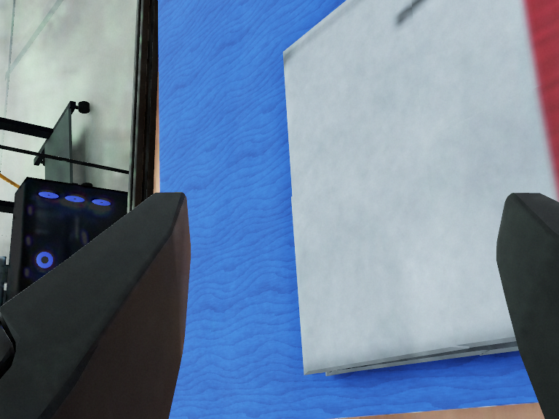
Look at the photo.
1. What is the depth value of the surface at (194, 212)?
0.427m.
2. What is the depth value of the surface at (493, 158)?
0.220m.
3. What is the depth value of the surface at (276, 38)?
0.373m.
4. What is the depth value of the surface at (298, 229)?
0.305m.
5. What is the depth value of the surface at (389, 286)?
0.251m.
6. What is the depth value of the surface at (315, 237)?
0.293m.
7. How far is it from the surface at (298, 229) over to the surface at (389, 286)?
0.066m.
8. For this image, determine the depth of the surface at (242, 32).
0.406m.
